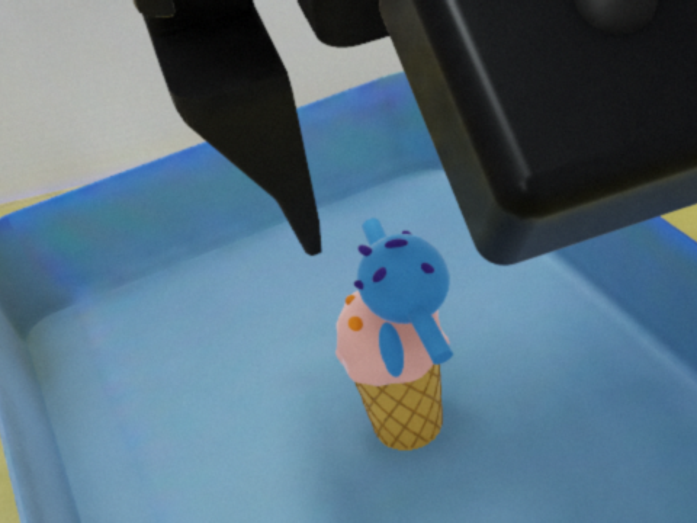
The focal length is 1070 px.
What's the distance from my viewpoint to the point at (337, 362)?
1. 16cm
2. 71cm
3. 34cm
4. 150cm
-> 3
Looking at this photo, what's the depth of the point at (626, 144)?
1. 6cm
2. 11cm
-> 2
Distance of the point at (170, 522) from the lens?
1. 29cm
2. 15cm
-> 1
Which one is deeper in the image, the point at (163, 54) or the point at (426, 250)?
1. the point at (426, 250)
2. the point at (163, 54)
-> 1
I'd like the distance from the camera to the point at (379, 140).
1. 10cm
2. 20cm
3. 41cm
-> 3
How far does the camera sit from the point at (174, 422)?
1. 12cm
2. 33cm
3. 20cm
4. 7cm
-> 2
